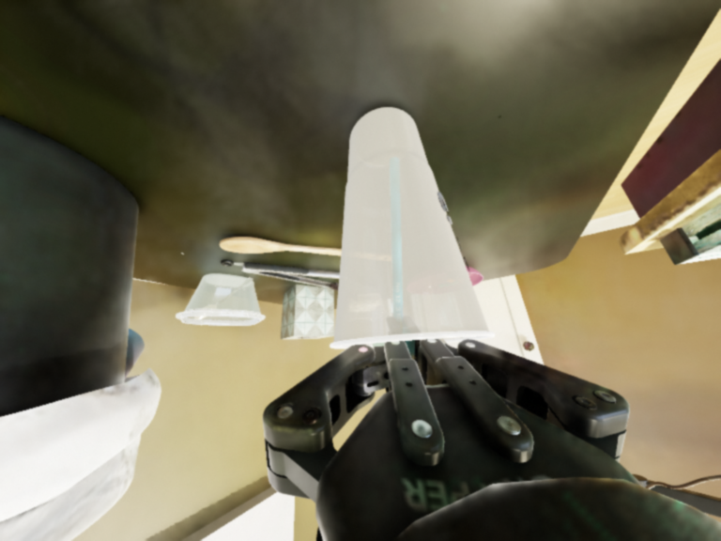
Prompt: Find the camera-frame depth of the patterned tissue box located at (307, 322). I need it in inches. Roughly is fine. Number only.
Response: 22

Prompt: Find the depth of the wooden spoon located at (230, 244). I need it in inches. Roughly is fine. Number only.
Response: 14

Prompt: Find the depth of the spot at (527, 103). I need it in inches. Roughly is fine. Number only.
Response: 7

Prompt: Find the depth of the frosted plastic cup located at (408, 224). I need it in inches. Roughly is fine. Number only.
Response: 5

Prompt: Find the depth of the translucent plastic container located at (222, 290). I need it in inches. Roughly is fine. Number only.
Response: 18

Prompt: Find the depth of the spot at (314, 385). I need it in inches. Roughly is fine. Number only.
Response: 4

